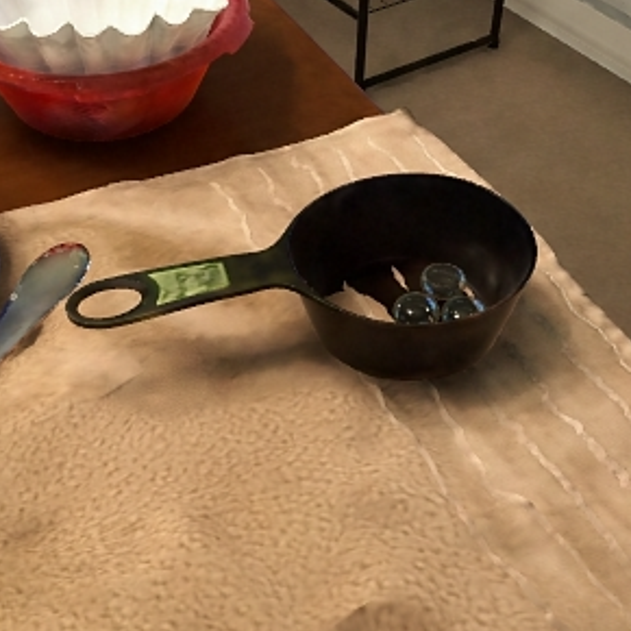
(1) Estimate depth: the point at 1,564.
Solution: Approximately 38.8 cm.
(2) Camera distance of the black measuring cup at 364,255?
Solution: Approximately 48.8 cm.
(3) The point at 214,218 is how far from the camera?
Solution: Approximately 51.6 cm.
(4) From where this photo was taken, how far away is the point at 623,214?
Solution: Approximately 179.2 cm.
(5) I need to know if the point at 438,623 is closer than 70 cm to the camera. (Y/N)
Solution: Y.
